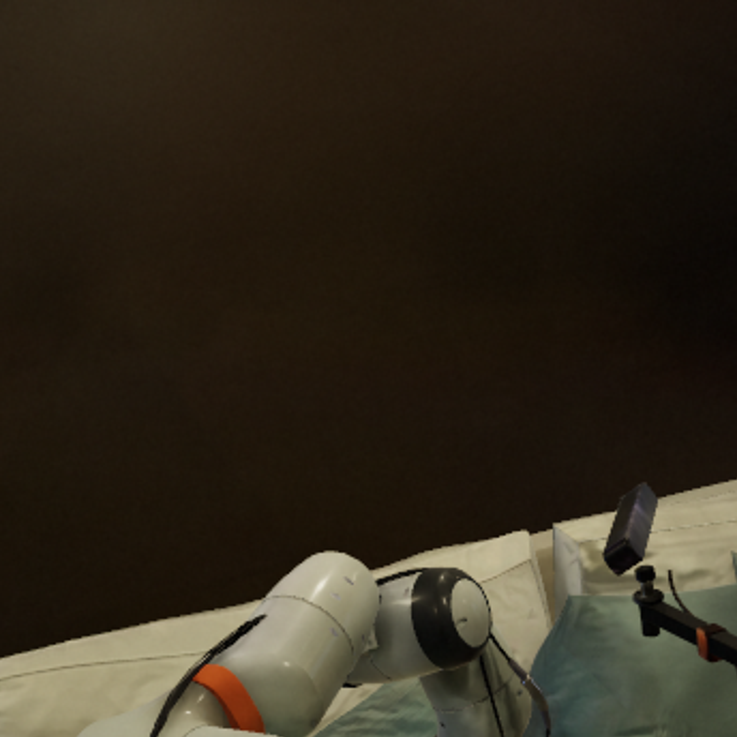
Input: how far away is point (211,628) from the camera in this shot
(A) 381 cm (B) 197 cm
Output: B
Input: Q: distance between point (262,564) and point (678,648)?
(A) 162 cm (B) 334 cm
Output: A
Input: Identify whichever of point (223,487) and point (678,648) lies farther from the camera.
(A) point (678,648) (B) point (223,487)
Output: B
